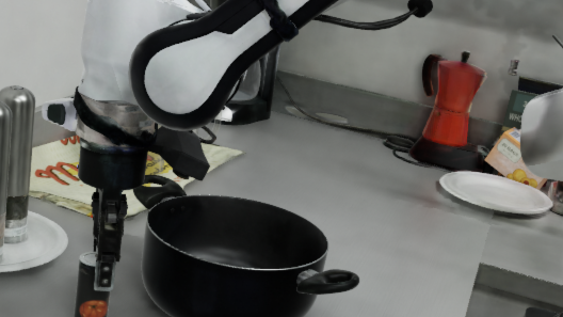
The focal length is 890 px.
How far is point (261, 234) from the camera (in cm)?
130.1
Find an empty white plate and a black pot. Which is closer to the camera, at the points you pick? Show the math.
Empty white plate: at (461, 184), depth ≈ 190.2 cm
Black pot: at (214, 288), depth ≈ 107.6 cm
Depths: 107.6 < 190.2
Answer: black pot
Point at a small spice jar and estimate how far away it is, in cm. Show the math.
Position in the image: (84, 312)
Opposite edges: (75, 300), (108, 303)
Apparent size = √((108 − 75)² + (303 − 300)²) = 33 px
True size ≈ 3.9 cm
Distance from the camera = focal length × true size / apparent size = 890 × 3.9 / 33 = 105.2 cm
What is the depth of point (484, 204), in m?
1.76
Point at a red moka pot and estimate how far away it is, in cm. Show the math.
Position in the image: (444, 131)
Opposite edges: (454, 60), (454, 147)
Apparent size = 147 − 60 = 87 px
True size ≈ 19.1 cm
Distance from the camera = focal length × true size / apparent size = 890 × 19.1 / 87 = 195.4 cm
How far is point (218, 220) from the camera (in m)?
1.29
